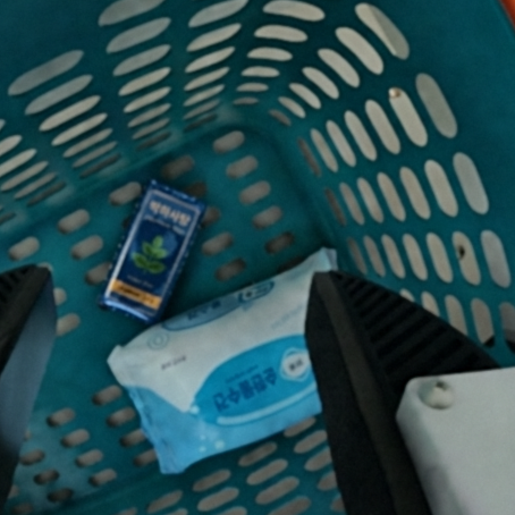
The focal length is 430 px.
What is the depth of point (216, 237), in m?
0.28
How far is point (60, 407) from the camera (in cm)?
26.7
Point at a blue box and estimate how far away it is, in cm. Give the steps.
Pixel: (143, 278)
Opposite edges: (125, 314), (179, 190)
Span in the image = √((179 - 125)² + (314 - 190)²) = 135 px
Actual span ≈ 7.8 cm
Depth = focal length × actual span / span in the image = 430 × 7.8 / 135 = 24.8 cm
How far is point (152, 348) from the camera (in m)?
0.23
